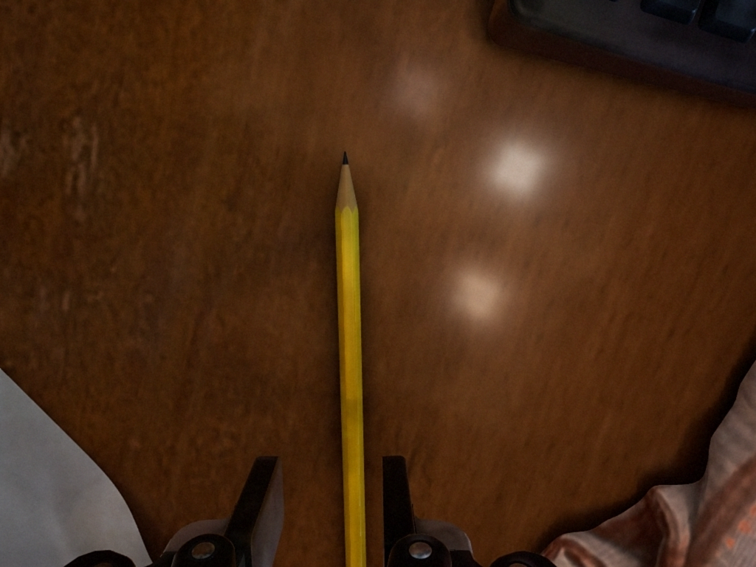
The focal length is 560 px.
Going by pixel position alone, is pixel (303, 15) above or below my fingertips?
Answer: above
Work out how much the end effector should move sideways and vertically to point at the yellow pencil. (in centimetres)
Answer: right by 0.3 / up by 6.7
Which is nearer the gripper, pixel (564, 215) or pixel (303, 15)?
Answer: pixel (564, 215)
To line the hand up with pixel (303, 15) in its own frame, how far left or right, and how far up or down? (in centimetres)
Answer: left by 1.1 / up by 13.6
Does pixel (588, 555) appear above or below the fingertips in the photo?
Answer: below
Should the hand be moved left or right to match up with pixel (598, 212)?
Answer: right
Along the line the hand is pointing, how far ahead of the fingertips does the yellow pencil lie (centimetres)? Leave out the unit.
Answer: 4.2
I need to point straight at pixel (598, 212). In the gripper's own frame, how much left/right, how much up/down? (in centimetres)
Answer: right by 8.8 / up by 7.4
